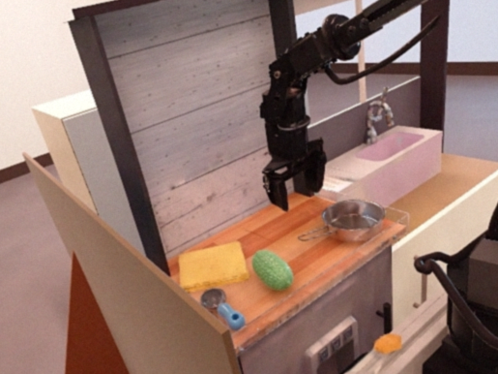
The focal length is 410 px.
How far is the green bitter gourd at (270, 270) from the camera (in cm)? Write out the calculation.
Actual size: about 4.2 cm
Endpoints: (261, 280), (282, 259)
Size in the image = sqrt((282 - 261)^2 + (280 - 259)^2) = 30 px
Distance from the camera = focal length * actual size / size in the image = 410 * 4.2 / 30 = 57.4 cm
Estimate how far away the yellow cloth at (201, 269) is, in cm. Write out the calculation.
Actual size: about 10.5 cm
Endpoints: (179, 274), (244, 260)
Size in the image = sqrt((244 - 179)^2 + (274 - 260)^2) = 66 px
Distance from the camera = focal length * actual size / size in the image = 410 * 10.5 / 66 = 65.2 cm
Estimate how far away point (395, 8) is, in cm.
34.3
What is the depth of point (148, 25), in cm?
58.0
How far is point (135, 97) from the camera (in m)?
0.60
